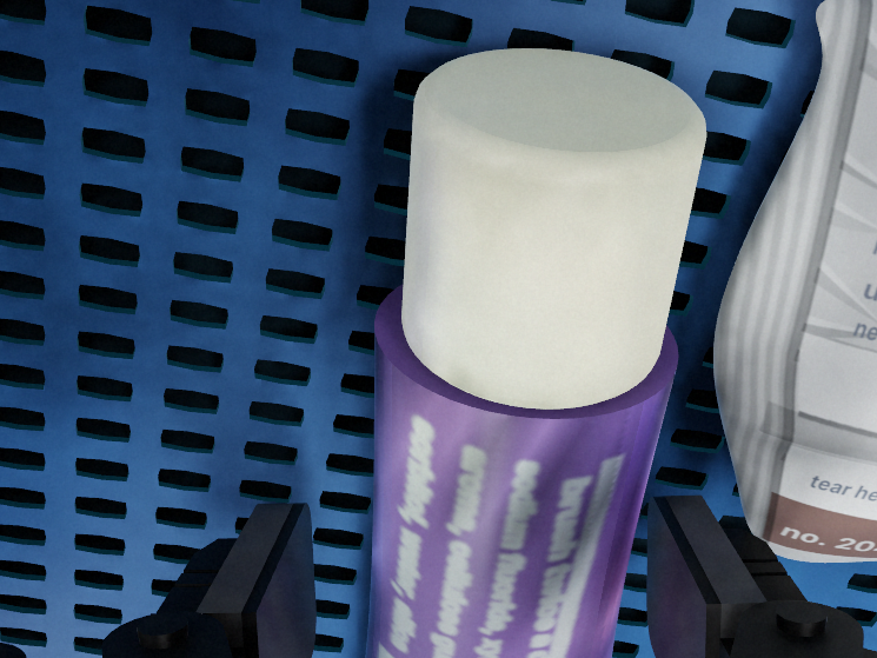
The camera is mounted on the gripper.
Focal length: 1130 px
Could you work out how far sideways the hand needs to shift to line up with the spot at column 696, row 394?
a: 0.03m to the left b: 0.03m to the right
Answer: b
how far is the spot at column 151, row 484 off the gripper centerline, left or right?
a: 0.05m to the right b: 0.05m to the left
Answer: b
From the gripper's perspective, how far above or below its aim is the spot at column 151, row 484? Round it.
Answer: 0.01m up
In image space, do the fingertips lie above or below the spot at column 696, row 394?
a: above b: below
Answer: b
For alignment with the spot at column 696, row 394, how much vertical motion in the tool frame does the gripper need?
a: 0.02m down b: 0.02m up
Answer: b
